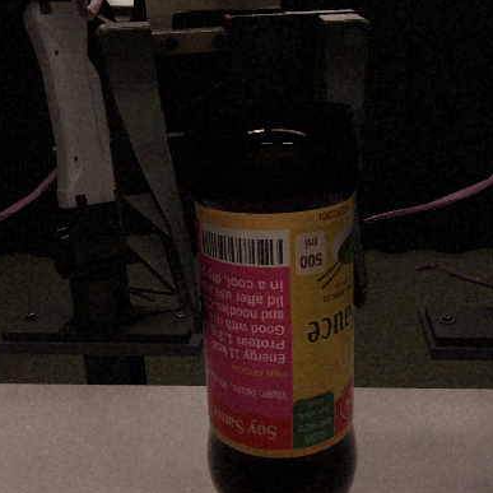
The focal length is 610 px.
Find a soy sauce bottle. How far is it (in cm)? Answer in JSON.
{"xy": [256, 321], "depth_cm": 21.6}
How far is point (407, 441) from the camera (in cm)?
48.5
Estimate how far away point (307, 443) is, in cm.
23.1
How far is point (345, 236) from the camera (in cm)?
21.9
